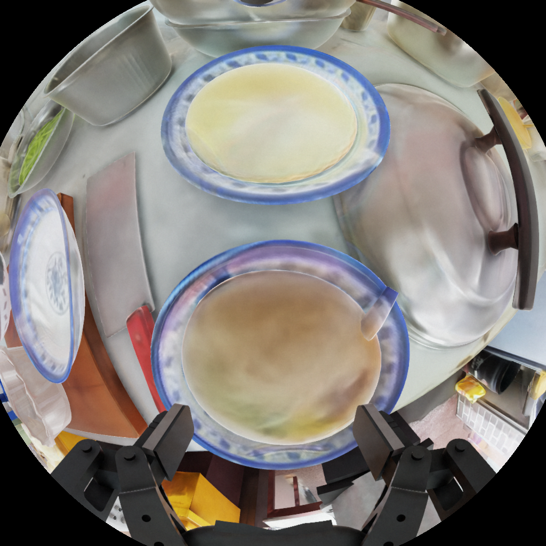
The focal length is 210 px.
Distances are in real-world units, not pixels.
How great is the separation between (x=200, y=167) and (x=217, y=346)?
0.389ft

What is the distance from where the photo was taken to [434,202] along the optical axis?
0.120 m

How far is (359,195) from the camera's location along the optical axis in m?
0.142

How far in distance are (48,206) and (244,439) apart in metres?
0.272

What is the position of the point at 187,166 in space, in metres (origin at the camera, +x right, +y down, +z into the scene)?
(-0.057, -0.071, 0.117)

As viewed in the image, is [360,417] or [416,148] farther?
[416,148]

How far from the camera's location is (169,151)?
0.372 ft

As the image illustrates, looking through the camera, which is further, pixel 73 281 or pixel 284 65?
pixel 284 65

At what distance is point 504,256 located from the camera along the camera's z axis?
0.115m

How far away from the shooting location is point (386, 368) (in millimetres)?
125

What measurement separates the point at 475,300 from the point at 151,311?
29.3cm

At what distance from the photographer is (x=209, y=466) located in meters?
0.575

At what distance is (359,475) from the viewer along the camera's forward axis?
0.161m

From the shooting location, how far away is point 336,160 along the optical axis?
4.82 inches

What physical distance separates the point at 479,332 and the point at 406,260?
0.492 ft

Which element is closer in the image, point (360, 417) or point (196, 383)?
point (360, 417)

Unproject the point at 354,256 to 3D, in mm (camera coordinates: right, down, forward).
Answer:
(64, -13, 155)

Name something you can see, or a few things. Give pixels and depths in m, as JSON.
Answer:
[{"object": "steel pot", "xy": [130, 93], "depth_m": 0.128}, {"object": "cleaver", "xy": [107, 254], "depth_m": 0.157}]
